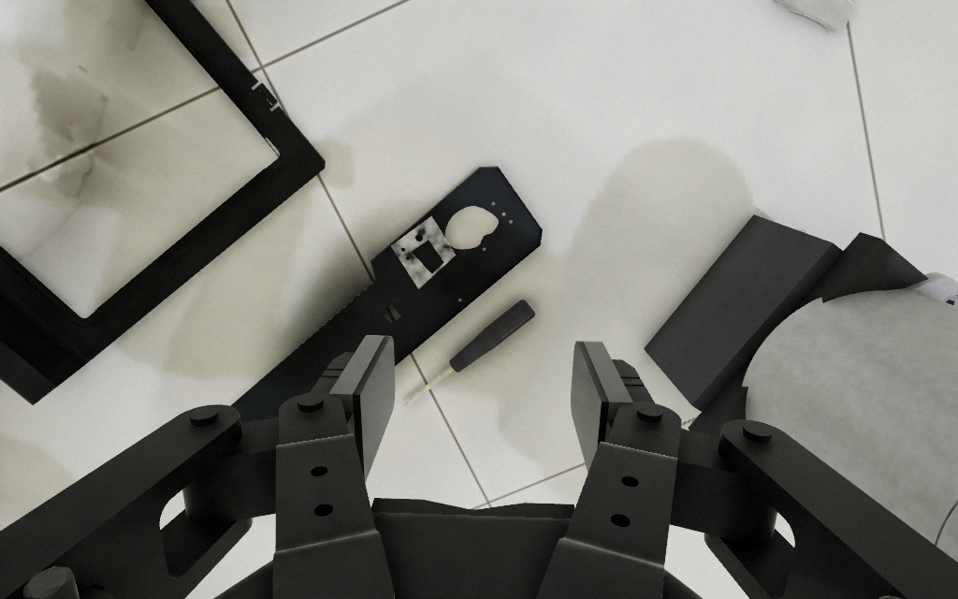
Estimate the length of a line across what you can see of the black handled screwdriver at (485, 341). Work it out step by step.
True size ≈ 13.6 cm
Edge pixels: (404, 405), (531, 305)
Size in the image = √((531 - 404)² + (405 - 305)²) = 162 px
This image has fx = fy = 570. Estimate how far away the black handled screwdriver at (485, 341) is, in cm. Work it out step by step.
Depth = focal length · true size / size in the image = 570 · 13.6 / 162 = 47.9 cm
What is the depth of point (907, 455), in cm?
27.4
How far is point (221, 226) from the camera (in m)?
0.43
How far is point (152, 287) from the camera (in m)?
0.44
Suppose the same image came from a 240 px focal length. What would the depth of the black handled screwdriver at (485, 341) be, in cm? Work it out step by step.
Depth = focal length · true size / size in the image = 240 · 13.6 / 162 = 20.1 cm
